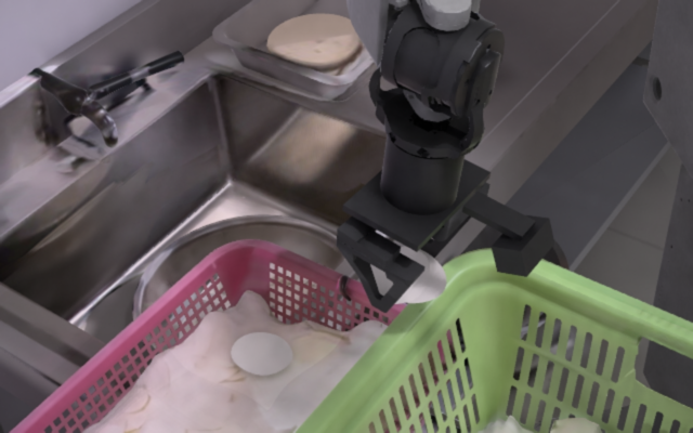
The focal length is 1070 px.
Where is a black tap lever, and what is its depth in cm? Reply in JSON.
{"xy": [175, 60], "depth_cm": 149.2}
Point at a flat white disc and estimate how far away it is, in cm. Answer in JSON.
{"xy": [273, 354], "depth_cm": 107.7}
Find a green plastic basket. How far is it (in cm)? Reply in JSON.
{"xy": [495, 298], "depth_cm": 94.6}
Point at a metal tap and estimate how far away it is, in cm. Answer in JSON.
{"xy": [99, 115], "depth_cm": 144.9}
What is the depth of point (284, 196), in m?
1.766
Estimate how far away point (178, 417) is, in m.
1.017
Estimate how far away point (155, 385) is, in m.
1.048
